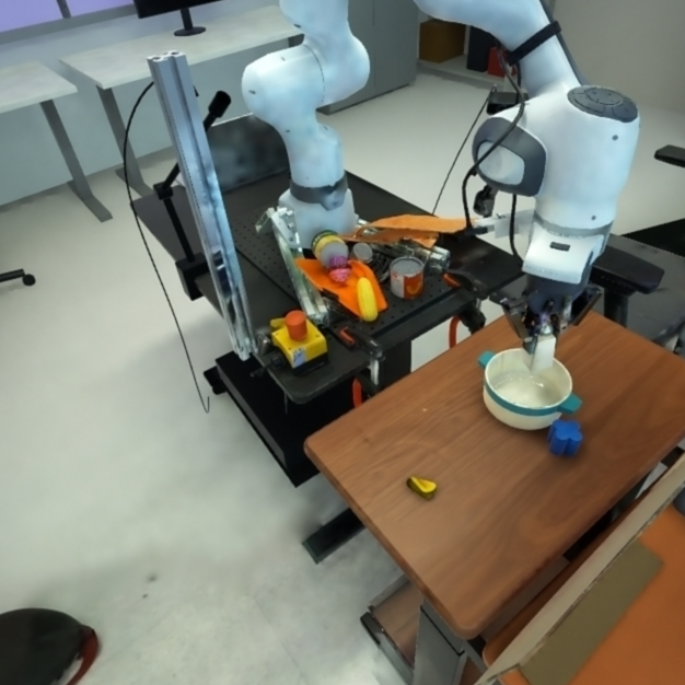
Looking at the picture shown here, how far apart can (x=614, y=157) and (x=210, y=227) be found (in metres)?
0.538

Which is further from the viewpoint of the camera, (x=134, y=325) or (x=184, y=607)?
(x=134, y=325)

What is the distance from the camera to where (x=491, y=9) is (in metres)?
0.596

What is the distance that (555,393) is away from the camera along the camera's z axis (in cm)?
83.7

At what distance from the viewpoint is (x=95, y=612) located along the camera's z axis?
4.471 feet

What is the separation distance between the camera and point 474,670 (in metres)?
1.177

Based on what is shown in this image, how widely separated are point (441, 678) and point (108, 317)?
1.934m

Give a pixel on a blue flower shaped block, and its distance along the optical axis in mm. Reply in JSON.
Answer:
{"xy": [569, 438], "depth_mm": 738}

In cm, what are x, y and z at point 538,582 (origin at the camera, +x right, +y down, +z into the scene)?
(48.3, 59.1, 130.3)

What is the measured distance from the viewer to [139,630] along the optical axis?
1.326 m

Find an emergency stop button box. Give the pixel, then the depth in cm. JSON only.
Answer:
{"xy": [308, 353], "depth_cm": 90.2}

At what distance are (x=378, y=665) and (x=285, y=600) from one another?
277 millimetres

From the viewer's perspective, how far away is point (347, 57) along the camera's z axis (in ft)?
2.862

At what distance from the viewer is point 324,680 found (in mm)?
1232

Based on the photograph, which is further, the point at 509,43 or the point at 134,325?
the point at 134,325

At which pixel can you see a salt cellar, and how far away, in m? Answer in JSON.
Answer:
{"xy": [543, 355], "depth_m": 0.759}

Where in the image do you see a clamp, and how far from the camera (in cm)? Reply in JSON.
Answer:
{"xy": [474, 313], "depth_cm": 104.7}

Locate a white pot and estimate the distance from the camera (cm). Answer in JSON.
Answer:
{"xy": [550, 394], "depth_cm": 84.0}

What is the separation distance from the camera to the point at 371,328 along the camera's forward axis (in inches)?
38.58

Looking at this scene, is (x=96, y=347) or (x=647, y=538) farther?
(x=96, y=347)

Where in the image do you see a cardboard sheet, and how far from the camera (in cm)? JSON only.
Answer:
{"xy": [618, 573], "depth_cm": 75.6}

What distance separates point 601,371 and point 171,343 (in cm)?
168.0

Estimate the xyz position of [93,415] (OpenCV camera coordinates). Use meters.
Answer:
(-0.913, 0.266, 1.846)
